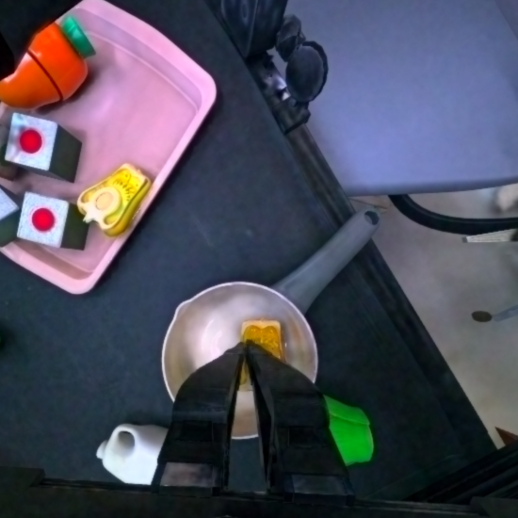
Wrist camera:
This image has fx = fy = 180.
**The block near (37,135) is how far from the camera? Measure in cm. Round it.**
14

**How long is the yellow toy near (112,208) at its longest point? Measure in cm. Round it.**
6

